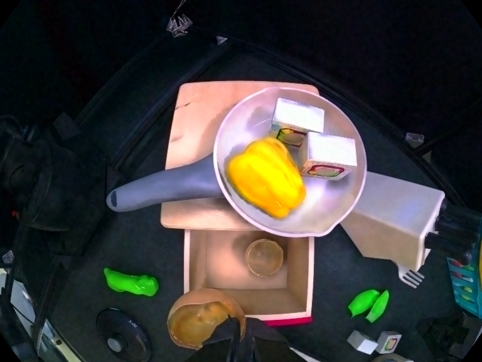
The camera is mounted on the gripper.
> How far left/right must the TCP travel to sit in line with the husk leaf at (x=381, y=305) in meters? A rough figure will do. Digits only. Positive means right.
+0.23
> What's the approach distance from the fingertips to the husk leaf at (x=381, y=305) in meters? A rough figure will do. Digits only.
0.13
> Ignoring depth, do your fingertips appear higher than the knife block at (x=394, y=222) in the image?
no
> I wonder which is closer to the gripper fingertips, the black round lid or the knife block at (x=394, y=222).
knife block
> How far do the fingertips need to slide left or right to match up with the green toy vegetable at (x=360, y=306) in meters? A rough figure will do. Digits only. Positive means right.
+0.18
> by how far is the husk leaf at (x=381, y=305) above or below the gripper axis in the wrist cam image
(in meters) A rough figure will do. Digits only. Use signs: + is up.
-0.11
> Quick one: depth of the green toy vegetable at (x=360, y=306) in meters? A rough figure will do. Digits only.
0.21
